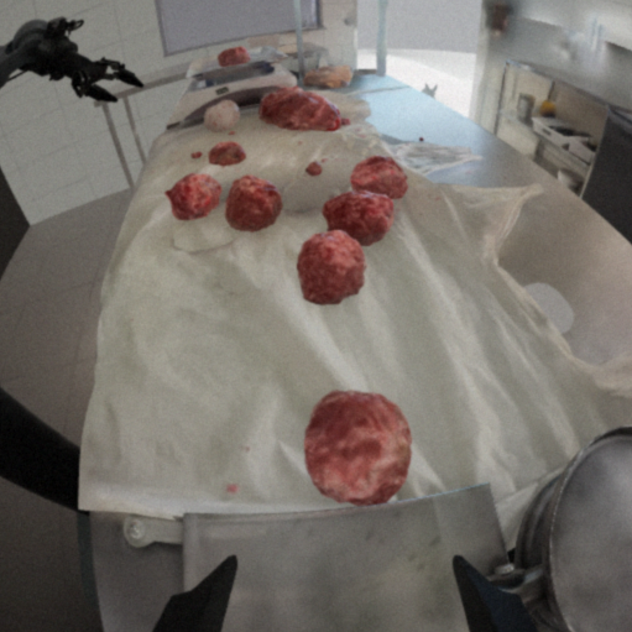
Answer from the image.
Q: If you stretched a string from the spot at pixel (x=421, y=593) straight to the spot at pixel (x=298, y=558), how long would it be (cm)? Leave out the unit.
A: 7.6
Q: The weighing pan seen at (x=205, y=69) and the spot at pixel (x=298, y=558): which of them is farther from the lens?
A: weighing pan seen at (x=205, y=69)
Q: Work out whether the spot at pixel (x=421, y=593) or the spot at pixel (x=64, y=24) is the more distant one.
A: spot at pixel (x=64, y=24)
